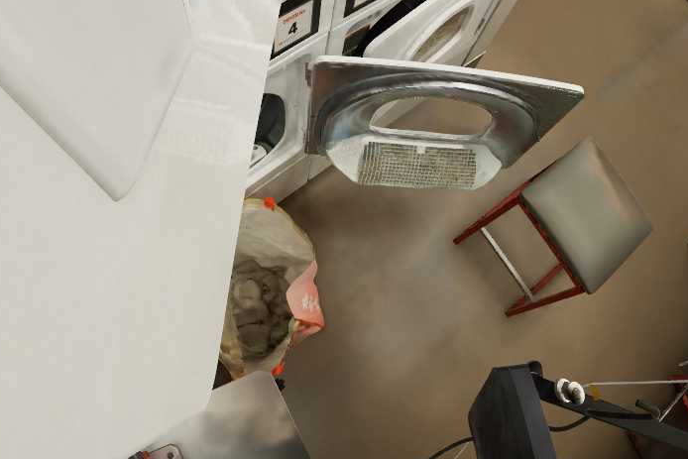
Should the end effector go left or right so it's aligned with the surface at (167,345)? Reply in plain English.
Left!
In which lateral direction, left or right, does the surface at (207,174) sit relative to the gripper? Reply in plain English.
Confirmed: left.
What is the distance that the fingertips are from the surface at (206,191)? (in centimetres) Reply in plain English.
About 5.9 centimetres straight-line.
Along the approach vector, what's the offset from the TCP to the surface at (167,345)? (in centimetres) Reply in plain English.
0.8 centimetres along the approach axis.
